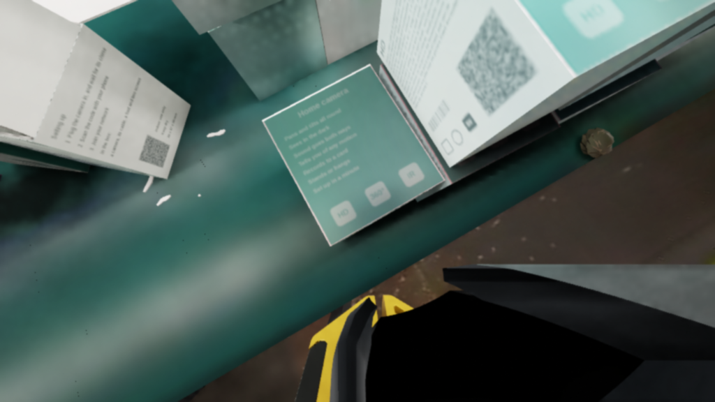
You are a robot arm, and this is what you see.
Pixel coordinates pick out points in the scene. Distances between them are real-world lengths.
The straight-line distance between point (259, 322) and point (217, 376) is 60 millimetres.
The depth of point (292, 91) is 250 millimetres.
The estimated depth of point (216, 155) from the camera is 240 millimetres.
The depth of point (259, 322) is 215 millimetres.
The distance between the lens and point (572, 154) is 237 millimetres.
